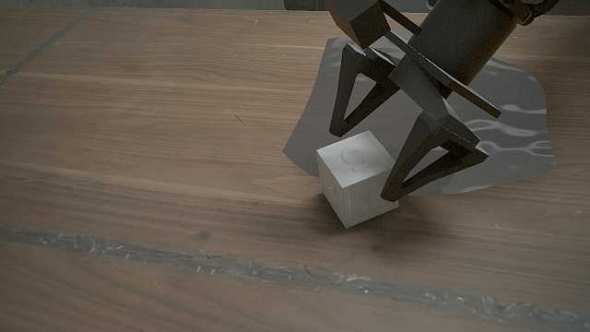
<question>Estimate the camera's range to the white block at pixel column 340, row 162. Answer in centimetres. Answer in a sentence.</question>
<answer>From where the picture was taken, the white block at pixel column 340, row 162 is about 41 cm away.</answer>
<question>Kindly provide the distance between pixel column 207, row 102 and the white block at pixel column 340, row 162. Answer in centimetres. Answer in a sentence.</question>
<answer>The white block at pixel column 340, row 162 lies at a distance from pixel column 207, row 102 of about 25 cm.</answer>
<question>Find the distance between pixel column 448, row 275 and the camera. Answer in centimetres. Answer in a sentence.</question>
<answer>Pixel column 448, row 275 is at a depth of 38 cm.</answer>
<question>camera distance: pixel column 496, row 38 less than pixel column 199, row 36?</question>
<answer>Yes.</answer>
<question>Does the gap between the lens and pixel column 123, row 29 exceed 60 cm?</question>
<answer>Yes.</answer>
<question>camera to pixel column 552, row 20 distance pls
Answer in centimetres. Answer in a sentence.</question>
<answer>From where the picture was taken, pixel column 552, row 20 is about 64 cm away.</answer>
